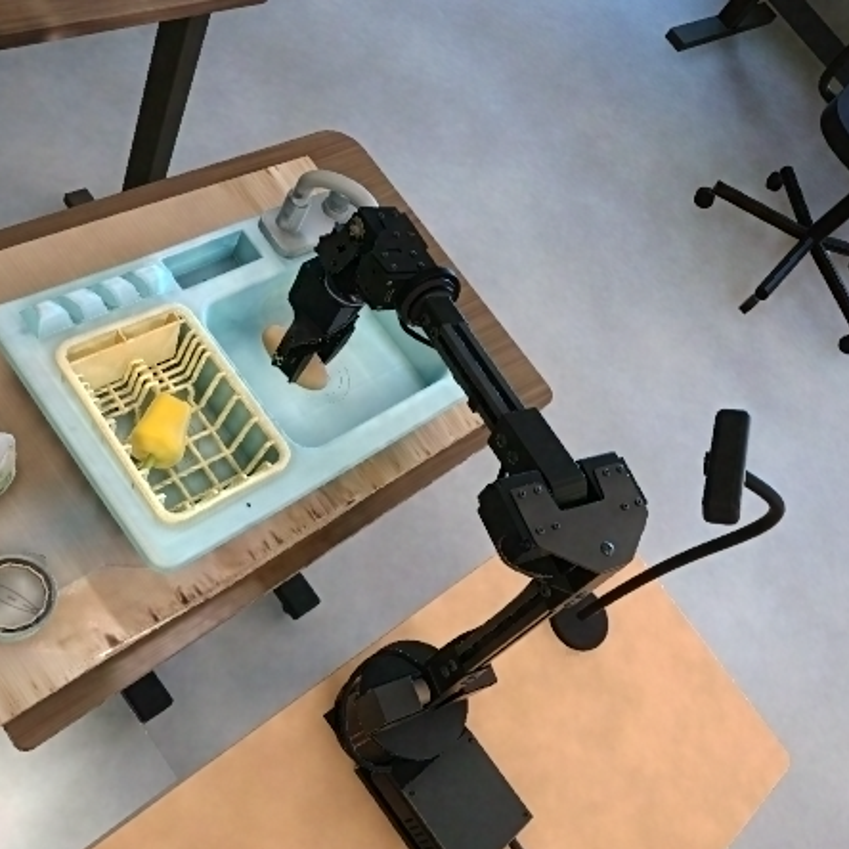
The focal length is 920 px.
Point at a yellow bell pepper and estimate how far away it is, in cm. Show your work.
Position in the image: (165, 446)
Edges: (140, 420), (185, 450)
Size in pixels = √((185 - 140)² + (450 - 420)²) = 54 px
True size ≈ 4.4 cm
Distance = focal length · true size / size in pixels = 920 · 4.4 / 54 = 75.0 cm
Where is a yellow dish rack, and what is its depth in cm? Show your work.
Position in the image: (79, 360)
Edges: (116, 321), (231, 497)
Size in pixels = √((231 - 116)² + (497 - 321)²) = 210 px
True size ≈ 18.3 cm
Distance = focal length · true size / size in pixels = 920 · 18.3 / 210 = 80.2 cm
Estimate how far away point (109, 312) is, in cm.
79.3
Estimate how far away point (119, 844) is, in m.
0.707
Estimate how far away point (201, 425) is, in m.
0.842
